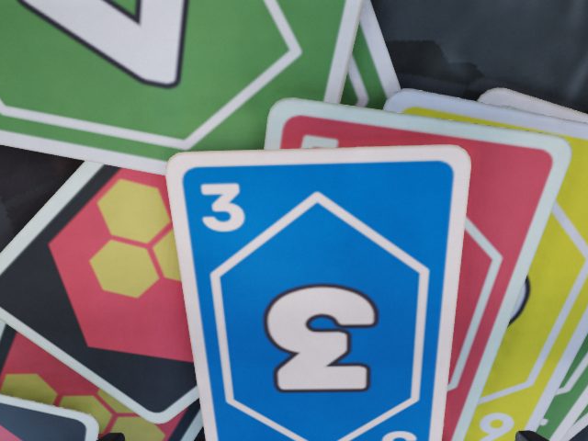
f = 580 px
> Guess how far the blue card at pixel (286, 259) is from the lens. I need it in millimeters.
116
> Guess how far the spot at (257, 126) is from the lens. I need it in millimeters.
107
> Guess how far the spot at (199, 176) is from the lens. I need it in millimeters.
108
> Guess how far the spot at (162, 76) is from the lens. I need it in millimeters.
104
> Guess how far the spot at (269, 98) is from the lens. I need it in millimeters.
105
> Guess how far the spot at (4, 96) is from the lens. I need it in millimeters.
106
